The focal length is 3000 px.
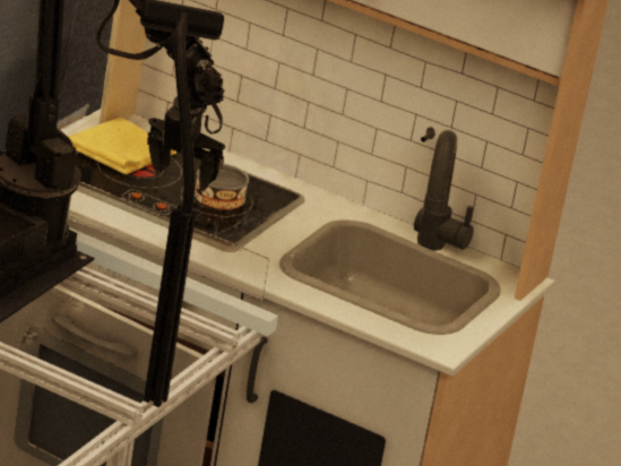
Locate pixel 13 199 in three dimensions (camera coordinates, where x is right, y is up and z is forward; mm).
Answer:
(-339, 38, 3427)

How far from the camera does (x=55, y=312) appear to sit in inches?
147.30

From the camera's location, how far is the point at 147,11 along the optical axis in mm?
3264

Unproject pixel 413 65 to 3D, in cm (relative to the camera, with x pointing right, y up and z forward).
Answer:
(12.7, 20.7, 369.1)

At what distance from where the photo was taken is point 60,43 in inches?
132.54

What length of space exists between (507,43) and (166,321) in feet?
1.942

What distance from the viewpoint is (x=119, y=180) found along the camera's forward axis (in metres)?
3.753

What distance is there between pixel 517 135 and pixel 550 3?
0.219 m

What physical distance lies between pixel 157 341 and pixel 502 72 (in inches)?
25.09

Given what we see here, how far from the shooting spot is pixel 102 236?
3.678m

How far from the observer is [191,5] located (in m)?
3.822

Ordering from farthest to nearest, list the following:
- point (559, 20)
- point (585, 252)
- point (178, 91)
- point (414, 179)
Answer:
point (585, 252) > point (414, 179) > point (559, 20) > point (178, 91)

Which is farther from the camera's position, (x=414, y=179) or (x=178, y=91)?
(x=414, y=179)

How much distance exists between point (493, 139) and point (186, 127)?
0.620m

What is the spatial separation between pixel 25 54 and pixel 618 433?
122.5cm

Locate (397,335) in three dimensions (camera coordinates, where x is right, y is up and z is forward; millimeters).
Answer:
(102, -120, 3530)

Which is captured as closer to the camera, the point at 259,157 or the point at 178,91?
the point at 178,91

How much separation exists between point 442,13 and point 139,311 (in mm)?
515

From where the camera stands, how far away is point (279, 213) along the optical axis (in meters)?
3.741

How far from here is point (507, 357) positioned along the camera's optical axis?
367.9 centimetres

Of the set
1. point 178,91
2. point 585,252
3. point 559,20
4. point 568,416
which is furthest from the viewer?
point 585,252

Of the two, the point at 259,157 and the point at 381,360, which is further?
the point at 259,157

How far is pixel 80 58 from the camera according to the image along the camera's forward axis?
4.223 m
